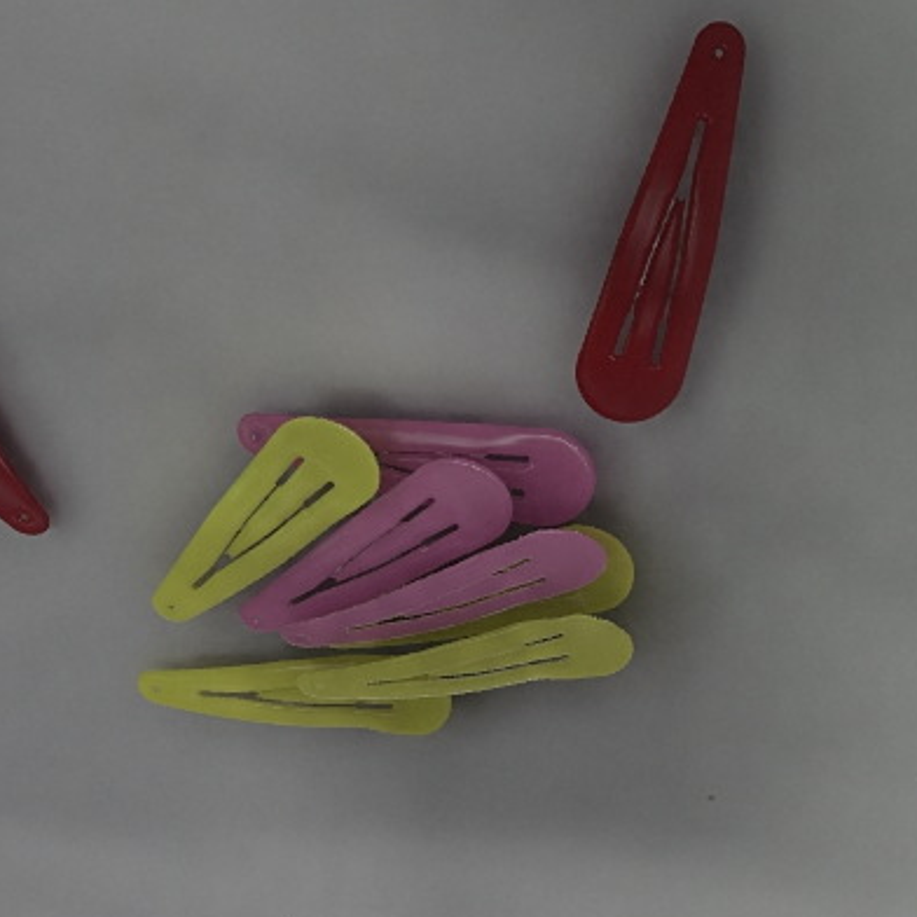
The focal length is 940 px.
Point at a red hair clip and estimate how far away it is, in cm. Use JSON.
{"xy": [702, 99], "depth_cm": 9.9}
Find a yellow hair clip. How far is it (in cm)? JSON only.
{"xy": [585, 642], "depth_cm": 12.4}
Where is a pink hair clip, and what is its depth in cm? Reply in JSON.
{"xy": [567, 567], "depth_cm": 11.6}
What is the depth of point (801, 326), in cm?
11.3
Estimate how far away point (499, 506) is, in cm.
11.3
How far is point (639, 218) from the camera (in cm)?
10.3
